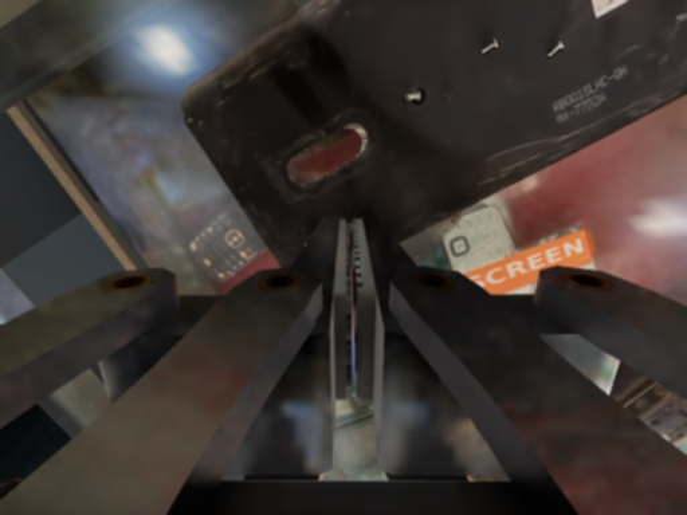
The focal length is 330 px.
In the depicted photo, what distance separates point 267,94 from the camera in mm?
103

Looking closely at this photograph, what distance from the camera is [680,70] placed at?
0.099 meters

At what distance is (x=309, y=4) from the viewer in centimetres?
9.4

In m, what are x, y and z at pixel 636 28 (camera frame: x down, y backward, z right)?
(-0.065, -0.095, 0.084)

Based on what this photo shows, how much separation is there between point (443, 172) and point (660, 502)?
103 millimetres

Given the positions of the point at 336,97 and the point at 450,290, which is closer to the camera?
the point at 450,290

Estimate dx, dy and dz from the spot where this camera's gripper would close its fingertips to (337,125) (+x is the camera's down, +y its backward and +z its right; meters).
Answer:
(-0.041, -0.002, -0.004)

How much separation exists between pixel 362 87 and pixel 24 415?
1.739 ft

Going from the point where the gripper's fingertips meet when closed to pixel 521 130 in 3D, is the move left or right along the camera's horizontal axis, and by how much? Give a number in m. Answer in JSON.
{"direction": "right", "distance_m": 0.053}

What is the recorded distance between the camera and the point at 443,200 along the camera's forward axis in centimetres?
11.3

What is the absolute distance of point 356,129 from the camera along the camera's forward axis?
10.8 cm

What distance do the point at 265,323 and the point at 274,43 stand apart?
0.094m

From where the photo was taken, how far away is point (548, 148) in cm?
10.6

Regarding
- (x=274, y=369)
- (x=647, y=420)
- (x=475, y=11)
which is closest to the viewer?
(x=274, y=369)

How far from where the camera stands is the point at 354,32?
0.097 m

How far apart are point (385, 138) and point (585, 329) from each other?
0.279ft

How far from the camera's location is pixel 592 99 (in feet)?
0.333

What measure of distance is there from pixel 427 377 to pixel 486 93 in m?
0.093

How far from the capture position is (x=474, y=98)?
0.334ft

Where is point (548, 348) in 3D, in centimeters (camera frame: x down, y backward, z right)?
(0.8, -3.0, 1.8)

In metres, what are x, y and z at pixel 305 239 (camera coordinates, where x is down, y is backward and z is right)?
(-0.006, -0.118, -0.014)

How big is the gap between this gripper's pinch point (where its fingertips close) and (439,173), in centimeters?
4.0

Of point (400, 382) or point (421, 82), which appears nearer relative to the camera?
point (400, 382)

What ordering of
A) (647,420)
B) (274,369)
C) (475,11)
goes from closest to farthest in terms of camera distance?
(274,369) → (475,11) → (647,420)

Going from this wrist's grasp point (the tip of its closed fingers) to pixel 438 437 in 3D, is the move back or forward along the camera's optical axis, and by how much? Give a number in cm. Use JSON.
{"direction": "back", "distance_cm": 5.9}

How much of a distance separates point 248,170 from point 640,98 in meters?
0.123

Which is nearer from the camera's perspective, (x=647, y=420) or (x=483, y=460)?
(x=483, y=460)
